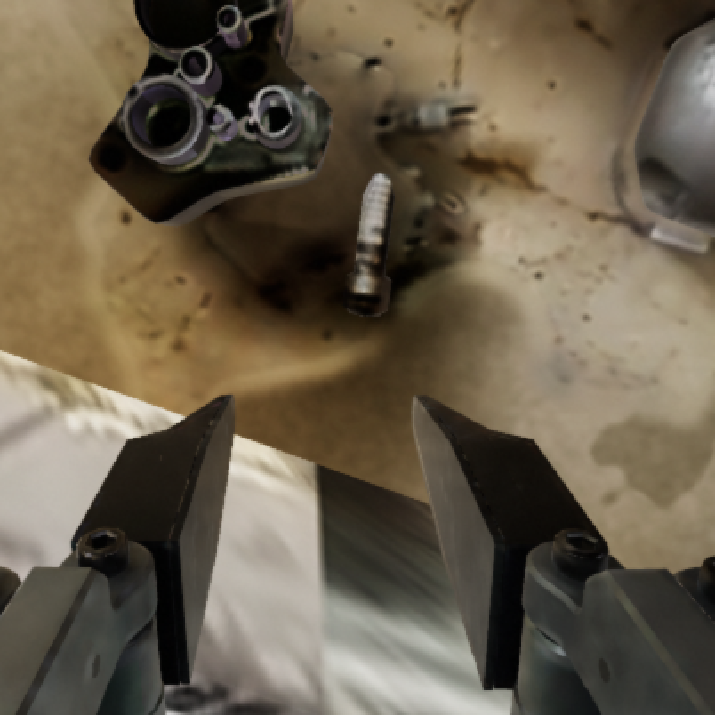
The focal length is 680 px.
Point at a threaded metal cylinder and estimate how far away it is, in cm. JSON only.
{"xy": [374, 237], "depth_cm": 25.7}
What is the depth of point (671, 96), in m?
0.25
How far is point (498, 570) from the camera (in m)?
0.08
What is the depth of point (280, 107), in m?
0.25
